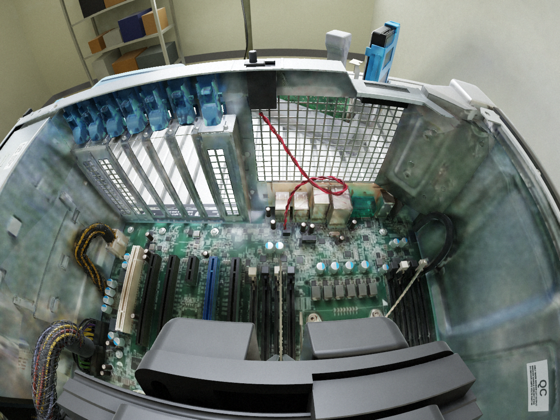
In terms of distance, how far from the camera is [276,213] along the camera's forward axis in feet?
0.750

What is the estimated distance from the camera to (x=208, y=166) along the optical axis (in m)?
0.178

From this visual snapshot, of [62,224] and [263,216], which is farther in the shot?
[263,216]

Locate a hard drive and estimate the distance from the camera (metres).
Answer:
(387,37), 0.253 metres

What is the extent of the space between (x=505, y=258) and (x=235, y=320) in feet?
0.671

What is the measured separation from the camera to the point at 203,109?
145mm

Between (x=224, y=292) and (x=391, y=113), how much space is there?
1.381 ft

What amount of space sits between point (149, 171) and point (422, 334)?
1.294 feet

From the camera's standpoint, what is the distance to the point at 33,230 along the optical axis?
0.374 ft

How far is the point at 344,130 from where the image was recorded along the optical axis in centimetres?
30.7

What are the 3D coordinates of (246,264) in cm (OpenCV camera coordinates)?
(-3.0, 4.9, 21.7)

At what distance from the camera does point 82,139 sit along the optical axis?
0.150 metres

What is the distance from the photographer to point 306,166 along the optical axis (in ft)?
0.680

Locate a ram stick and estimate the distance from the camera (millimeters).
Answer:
(281, 303), 143 millimeters

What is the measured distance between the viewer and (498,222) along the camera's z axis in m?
0.120

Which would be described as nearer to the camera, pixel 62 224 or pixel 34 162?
pixel 34 162

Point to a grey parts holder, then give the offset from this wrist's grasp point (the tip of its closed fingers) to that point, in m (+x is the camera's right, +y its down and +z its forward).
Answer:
(339, 50), offset (0.078, -0.307, 0.134)

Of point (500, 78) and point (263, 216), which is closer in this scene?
point (263, 216)

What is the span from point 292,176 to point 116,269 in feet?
0.670

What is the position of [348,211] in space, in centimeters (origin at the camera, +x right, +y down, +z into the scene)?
(6.1, 0.1, 21.4)
